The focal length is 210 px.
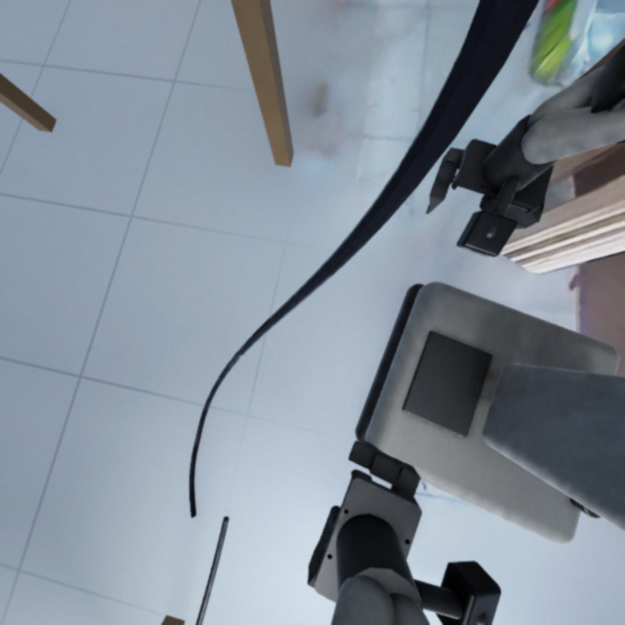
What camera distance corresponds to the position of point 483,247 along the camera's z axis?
24.6cm

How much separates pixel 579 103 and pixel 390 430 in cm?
55.1

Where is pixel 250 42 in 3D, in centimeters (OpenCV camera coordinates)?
(-13.6, -59.4, 47.1)

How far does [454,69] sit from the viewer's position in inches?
2.81

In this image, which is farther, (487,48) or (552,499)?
(552,499)

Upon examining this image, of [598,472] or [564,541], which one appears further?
[564,541]

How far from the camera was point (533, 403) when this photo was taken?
0.348m

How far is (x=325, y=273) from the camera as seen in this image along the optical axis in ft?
0.702

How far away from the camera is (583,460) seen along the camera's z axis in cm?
26.6

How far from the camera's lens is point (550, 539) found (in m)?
0.462

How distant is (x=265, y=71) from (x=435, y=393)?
2.836 feet

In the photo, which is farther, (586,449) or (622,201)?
(622,201)

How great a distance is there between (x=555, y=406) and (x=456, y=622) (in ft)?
1.008

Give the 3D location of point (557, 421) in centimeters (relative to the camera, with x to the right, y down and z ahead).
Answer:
(35.1, 15.6, 30.8)

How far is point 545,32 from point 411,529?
4.772ft

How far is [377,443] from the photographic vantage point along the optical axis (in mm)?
497

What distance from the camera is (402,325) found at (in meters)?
0.609
